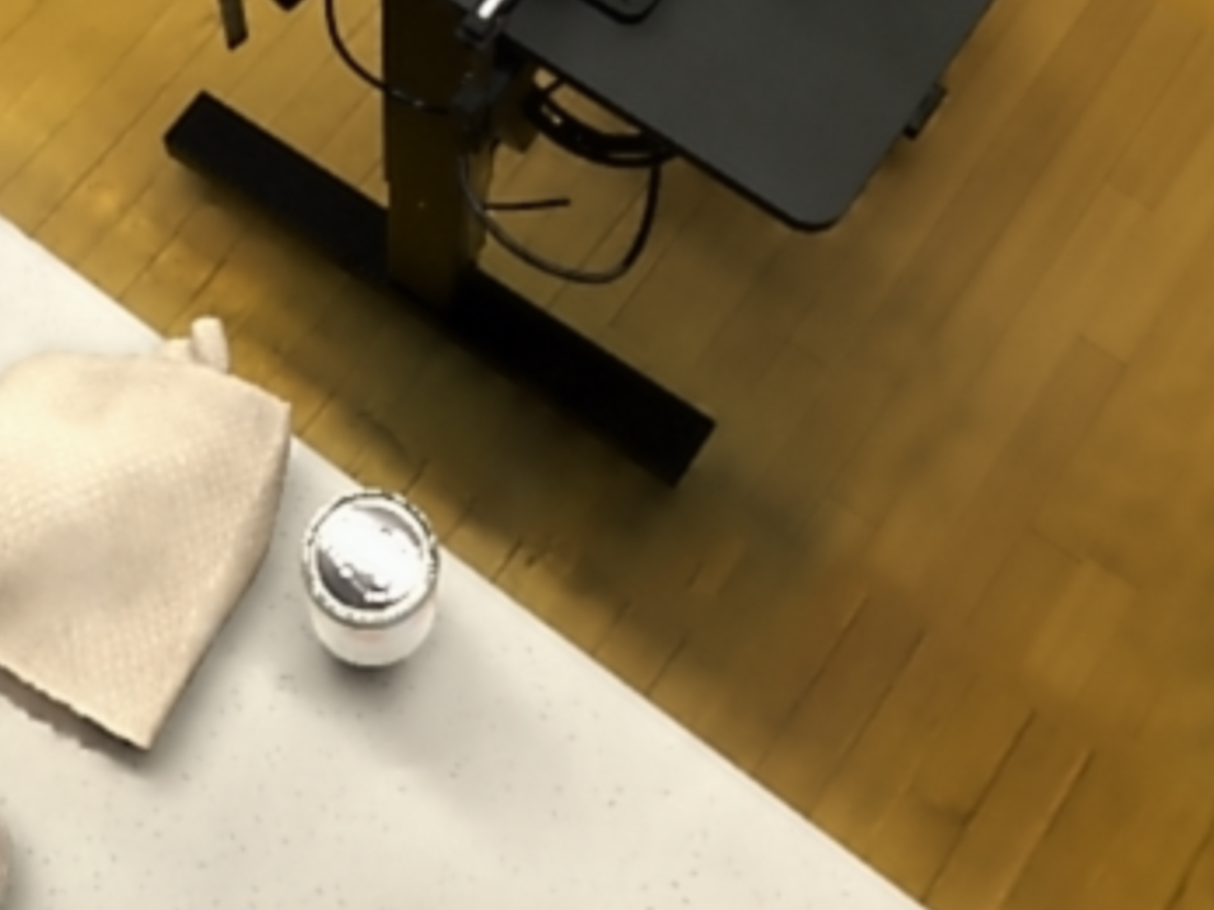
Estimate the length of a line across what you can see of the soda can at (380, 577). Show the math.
Physical size ≈ 5.3 cm
Opposite edges: (305, 577), (437, 577)
Apparent size = 437 − 305 = 132 px
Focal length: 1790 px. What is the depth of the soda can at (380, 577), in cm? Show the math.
Depth = focal length × physical size ÷ apparent size = 1790 × 5.3 ÷ 132 = 71.9 cm
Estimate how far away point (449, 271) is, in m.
1.62
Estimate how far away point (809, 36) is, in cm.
99.0
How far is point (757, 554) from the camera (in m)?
1.70
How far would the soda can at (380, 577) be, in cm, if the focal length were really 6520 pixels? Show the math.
Depth = focal length × physical size ÷ apparent size = 6520 × 5.3 ÷ 132 = 261.8 cm
